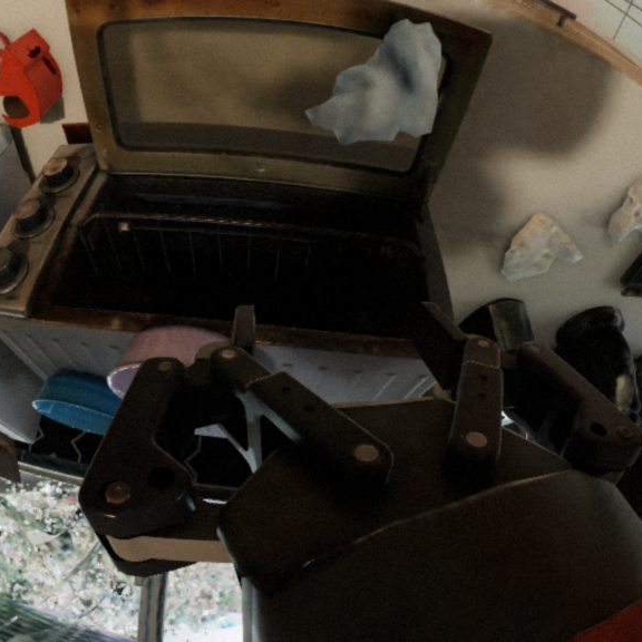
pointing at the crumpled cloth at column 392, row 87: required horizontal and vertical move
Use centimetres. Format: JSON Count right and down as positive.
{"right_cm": 7, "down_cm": -12}

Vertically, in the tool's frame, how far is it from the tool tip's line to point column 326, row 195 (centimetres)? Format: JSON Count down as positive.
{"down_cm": -2}

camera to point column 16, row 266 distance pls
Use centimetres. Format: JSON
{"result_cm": 28}

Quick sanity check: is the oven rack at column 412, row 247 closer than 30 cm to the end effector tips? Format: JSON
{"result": true}

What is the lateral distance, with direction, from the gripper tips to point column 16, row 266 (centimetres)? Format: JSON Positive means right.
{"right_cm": -24}

